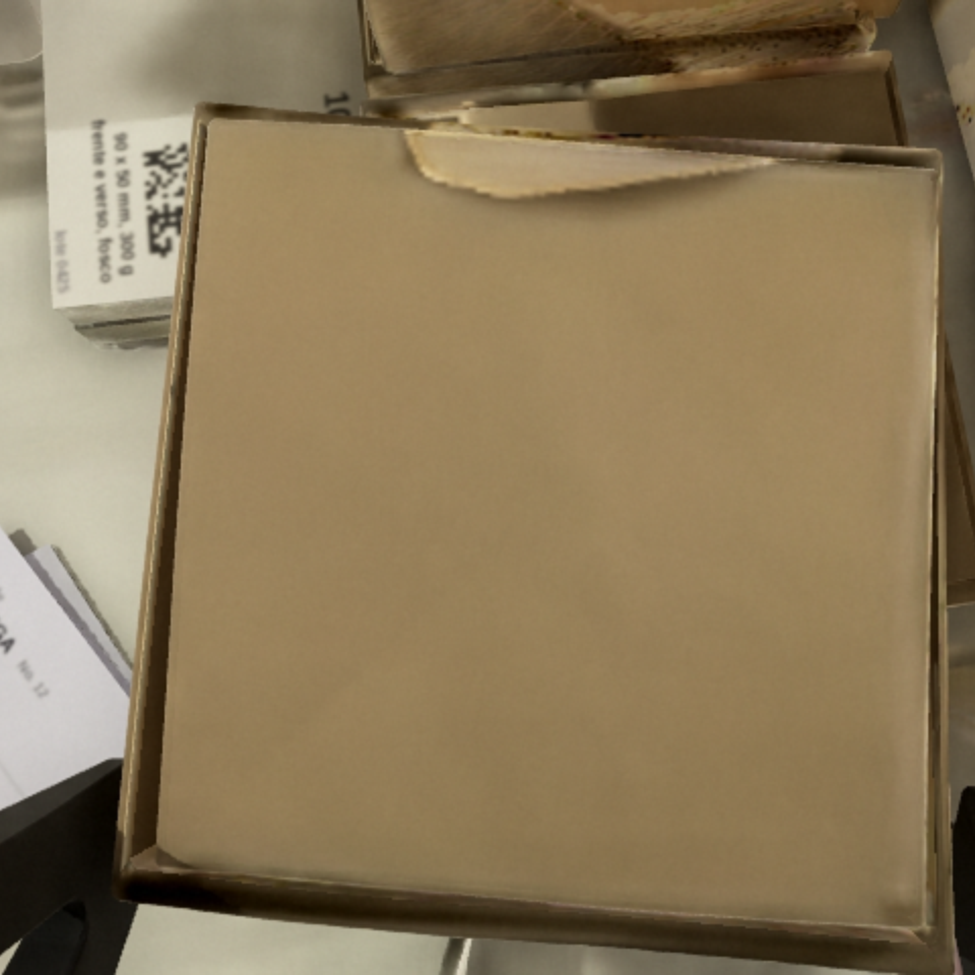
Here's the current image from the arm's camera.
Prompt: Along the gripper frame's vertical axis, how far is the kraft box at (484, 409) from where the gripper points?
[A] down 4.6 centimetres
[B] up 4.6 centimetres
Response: B

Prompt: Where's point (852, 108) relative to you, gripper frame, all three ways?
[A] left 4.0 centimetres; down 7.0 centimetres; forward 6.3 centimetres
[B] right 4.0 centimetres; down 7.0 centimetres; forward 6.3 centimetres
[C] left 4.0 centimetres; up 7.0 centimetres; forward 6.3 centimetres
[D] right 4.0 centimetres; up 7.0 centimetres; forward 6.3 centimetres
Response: D

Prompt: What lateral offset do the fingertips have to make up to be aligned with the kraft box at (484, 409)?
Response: Left 0.6 centimetres

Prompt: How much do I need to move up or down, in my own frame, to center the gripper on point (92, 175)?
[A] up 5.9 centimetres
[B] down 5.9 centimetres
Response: A

